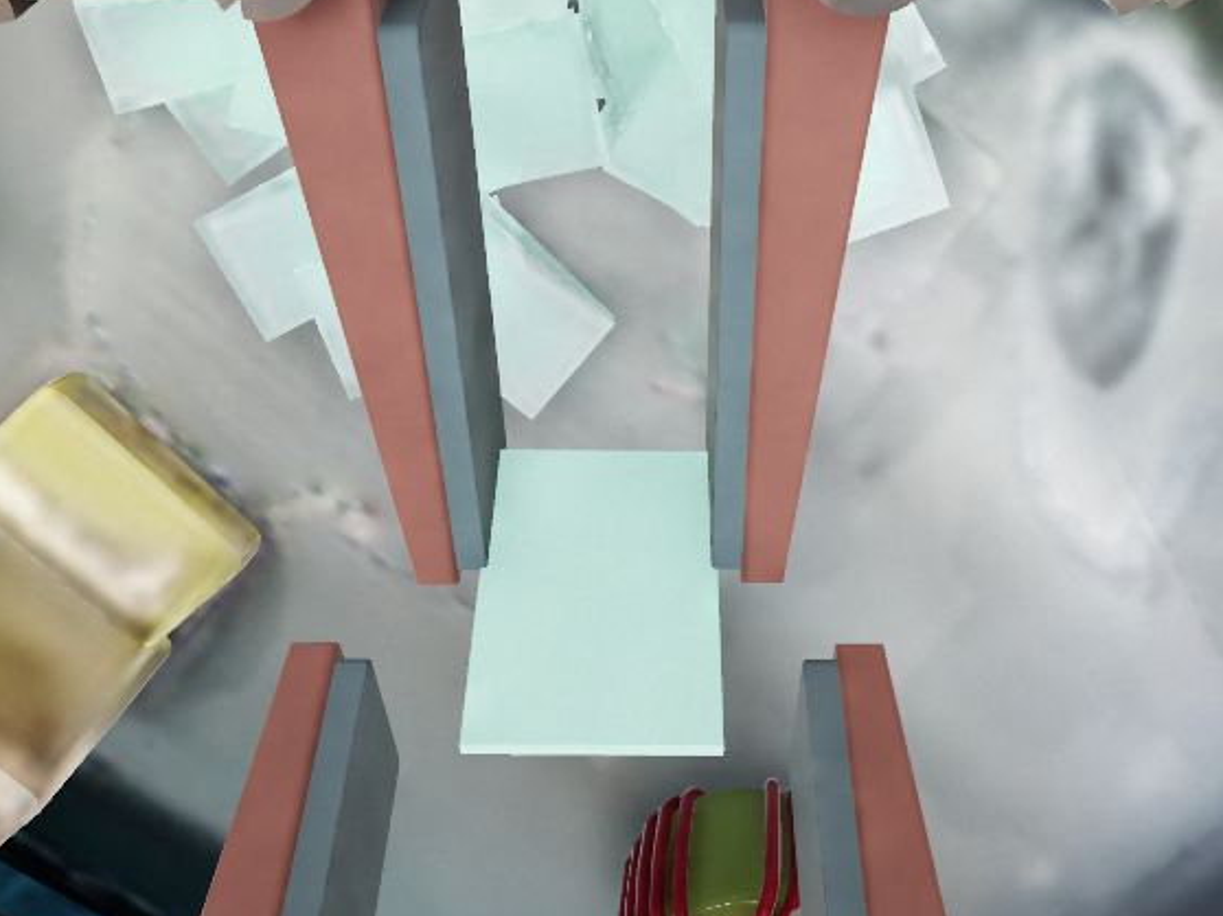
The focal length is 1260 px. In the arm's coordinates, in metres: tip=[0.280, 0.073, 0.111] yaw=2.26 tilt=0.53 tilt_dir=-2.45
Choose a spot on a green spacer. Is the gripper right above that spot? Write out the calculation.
Green spacer: at (601, 623)
Where the gripper would land: (626, 391)
Offset right in the picture ≈ 0.002 m
Offset up in the picture ≈ 0.007 m (measured in the arm's xy plane; from this camera angle, the point appears below the landing spot)
Picture right, in the arm's axes = (cos(yaw), sin(yaw)) = (cos(2.26), sin(2.26)) = (-0.636, 0.772)
Picture up, in the arm's axes = (-sin(yaw), cos(yaw)) = (-0.772, -0.636)
Move = offset right * picture right + offset up * picture up = 0.002 * (-0.636, 0.772) + 0.007 * (-0.772, -0.636) = (-0.007, -0.003) m
New position = tip + move = (0.280, 0.073) + (-0.007, -0.003) = (0.273, 0.070) m
Length of the move = sqrt((-0.007)^2 + (-0.003)^2) = 0.008 m
Lined up (within 0.02 m)? 0.008 < 0.02, so yes
